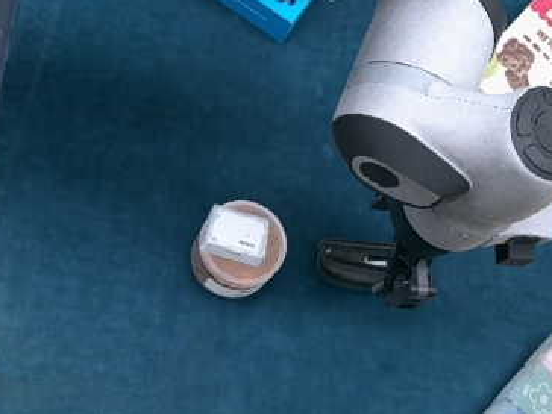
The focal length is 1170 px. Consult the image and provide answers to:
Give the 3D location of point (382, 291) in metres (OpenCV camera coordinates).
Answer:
(0.101, 0.080, 1.097)

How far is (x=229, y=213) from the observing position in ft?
3.546

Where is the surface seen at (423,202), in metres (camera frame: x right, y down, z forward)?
(0.111, -0.003, 0.872)

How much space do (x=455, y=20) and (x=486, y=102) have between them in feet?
0.243

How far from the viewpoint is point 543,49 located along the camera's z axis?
4.185 feet

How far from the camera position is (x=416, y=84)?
0.836 m

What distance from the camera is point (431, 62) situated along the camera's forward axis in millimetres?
844

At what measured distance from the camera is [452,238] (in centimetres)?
93.8

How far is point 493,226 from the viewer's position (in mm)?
911

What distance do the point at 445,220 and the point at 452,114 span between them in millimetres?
122

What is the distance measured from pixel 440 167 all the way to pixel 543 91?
0.090m

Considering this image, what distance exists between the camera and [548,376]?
45.92 inches

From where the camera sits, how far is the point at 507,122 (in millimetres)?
811

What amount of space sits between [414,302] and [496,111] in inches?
10.83
